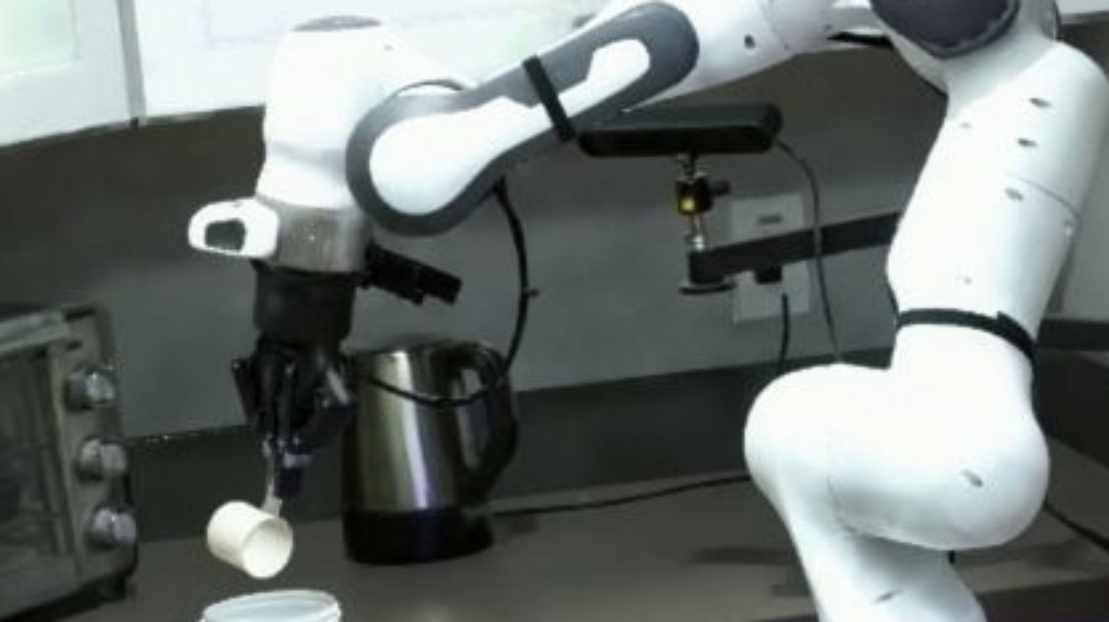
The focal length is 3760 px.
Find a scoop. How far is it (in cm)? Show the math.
Pixel: (235, 527)
Edges: (235, 502), (271, 573)
Apparent size = sqrt((271 - 235)^2 + (573 - 502)^2) = 80 px
True size ≈ 6.0 cm
Distance = focal length * true size / apparent size = 3760 * 6.0 / 80 = 282.0 cm
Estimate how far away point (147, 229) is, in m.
3.635
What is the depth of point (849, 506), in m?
2.496
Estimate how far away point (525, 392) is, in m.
3.714
